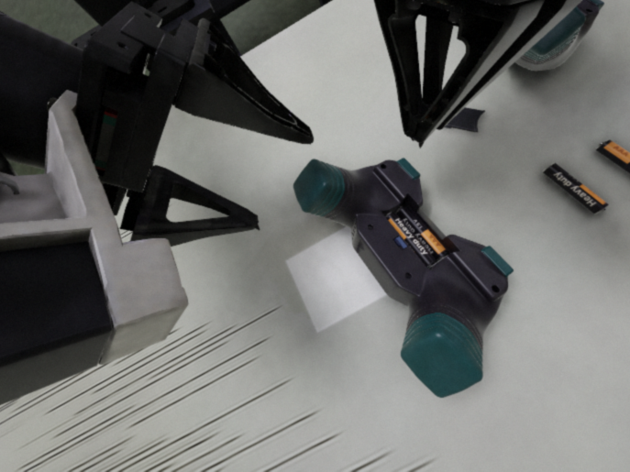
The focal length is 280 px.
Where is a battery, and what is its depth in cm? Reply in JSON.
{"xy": [414, 246], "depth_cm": 19.1}
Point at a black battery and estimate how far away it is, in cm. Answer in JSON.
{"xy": [583, 195], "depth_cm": 19.7}
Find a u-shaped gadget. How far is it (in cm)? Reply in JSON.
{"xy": [453, 361], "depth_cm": 13.5}
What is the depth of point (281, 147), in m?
0.287
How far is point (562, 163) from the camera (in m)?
0.216
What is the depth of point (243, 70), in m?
0.148
